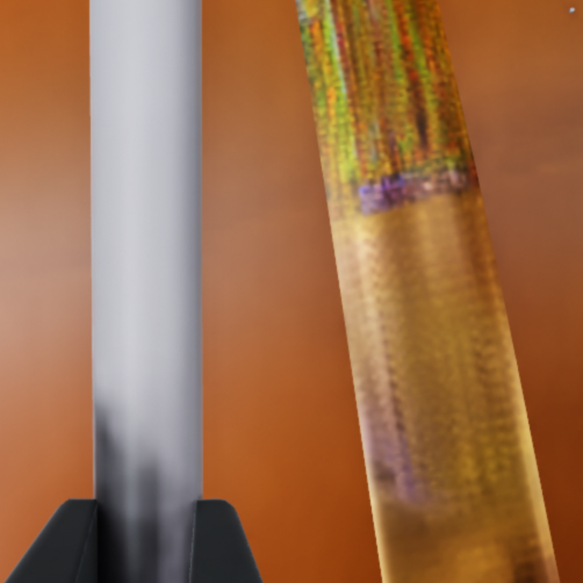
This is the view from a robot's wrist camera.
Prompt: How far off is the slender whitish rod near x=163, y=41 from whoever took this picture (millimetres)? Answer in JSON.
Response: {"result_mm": 93}

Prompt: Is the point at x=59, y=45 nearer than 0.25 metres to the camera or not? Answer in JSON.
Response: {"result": true}

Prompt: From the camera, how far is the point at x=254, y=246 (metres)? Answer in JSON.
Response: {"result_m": 0.153}

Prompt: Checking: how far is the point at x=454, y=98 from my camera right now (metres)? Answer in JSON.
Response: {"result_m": 0.152}

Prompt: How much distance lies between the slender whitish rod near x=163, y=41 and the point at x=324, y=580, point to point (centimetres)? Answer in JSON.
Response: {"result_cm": 8.9}

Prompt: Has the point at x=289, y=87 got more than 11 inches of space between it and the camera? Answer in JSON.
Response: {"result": false}

